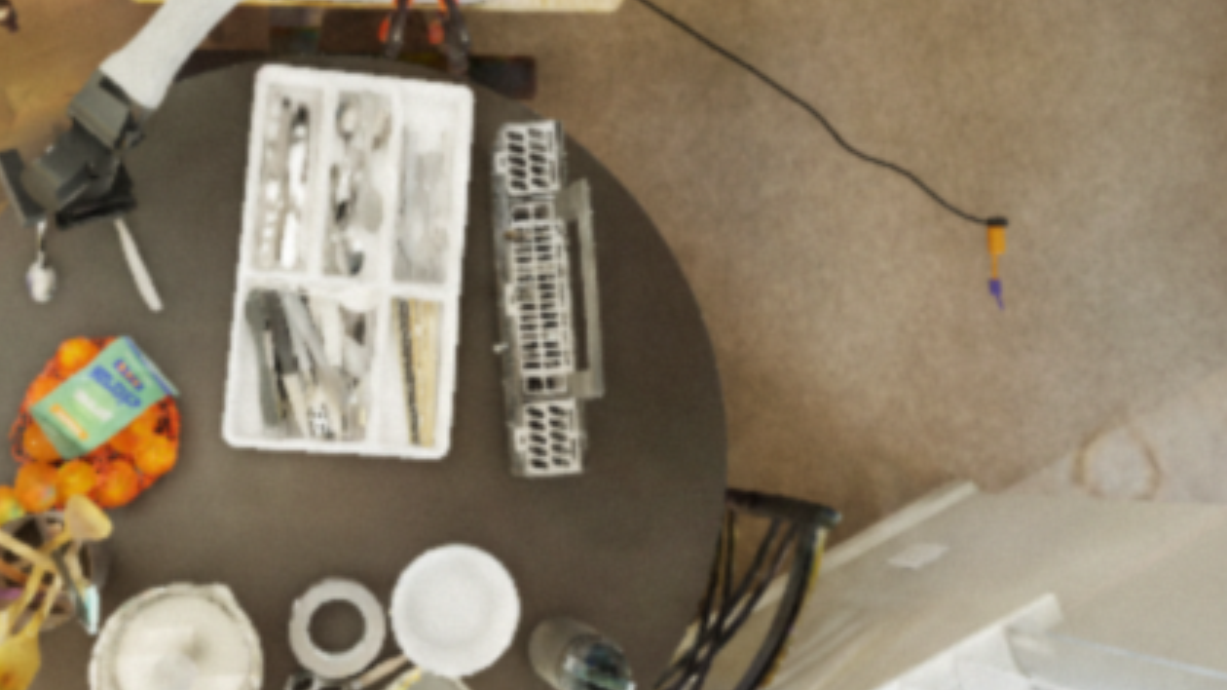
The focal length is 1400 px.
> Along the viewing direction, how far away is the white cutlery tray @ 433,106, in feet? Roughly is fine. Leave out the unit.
6
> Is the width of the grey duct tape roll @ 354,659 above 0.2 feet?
yep
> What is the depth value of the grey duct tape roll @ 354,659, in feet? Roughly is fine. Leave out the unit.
6
